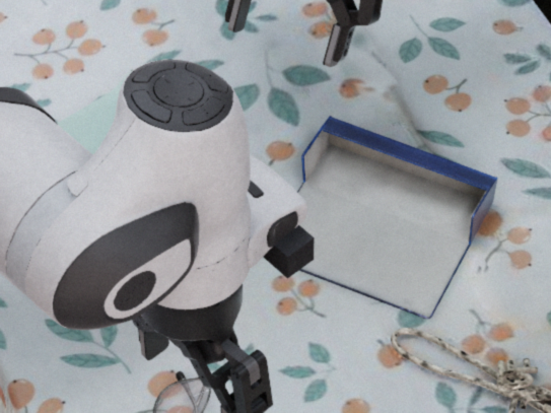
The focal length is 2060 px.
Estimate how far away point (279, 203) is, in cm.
142.4
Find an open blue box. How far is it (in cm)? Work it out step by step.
Pixel: (400, 236)
Endpoints: (299, 188), (467, 250)
Apparent size = √((467 - 299)² + (250 - 188)²) = 179 px
Real size ≈ 15.9 cm
Distance = focal length · real size / apparent size = 2060 · 15.9 / 179 = 183.0 cm
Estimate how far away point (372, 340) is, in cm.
170.5
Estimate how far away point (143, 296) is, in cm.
129.9
